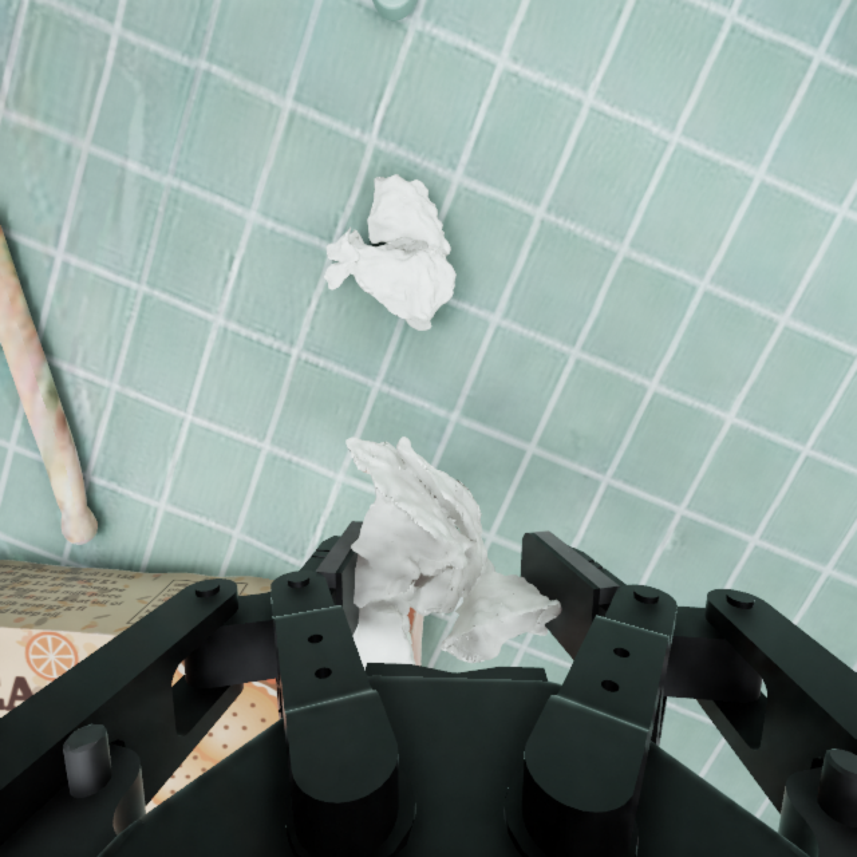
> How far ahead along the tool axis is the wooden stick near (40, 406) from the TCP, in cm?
7.0cm
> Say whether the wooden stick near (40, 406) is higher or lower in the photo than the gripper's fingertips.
Higher
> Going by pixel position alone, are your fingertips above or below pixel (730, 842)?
Above
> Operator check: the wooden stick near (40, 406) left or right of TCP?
Left
